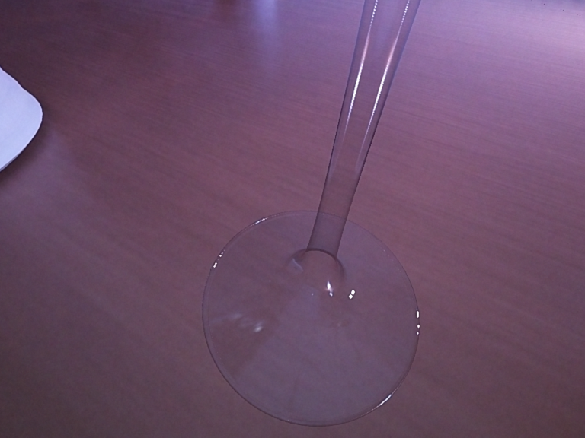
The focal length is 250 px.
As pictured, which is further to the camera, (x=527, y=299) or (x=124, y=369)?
(x=527, y=299)

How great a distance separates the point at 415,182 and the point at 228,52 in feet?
0.74

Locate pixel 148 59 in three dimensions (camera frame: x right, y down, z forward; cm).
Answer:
(-13.0, -14.4, 22.1)

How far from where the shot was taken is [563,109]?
0.671 ft

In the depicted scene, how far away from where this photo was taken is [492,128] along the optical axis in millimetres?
176

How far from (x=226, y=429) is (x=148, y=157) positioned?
0.420 ft

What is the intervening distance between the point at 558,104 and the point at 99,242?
344 millimetres

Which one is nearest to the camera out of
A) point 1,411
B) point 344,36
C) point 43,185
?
point 1,411

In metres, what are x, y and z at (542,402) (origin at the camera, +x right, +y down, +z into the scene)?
(0.074, 0.054, 0.072)

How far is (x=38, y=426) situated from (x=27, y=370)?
0.053 ft

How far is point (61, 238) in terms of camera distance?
3.88 inches

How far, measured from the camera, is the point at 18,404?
66 millimetres

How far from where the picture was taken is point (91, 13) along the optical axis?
0.30m

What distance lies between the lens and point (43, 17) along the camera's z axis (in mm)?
284

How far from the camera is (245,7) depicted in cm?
37.6

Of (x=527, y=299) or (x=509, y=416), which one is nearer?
(x=509, y=416)

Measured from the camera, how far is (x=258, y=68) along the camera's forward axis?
0.730 feet
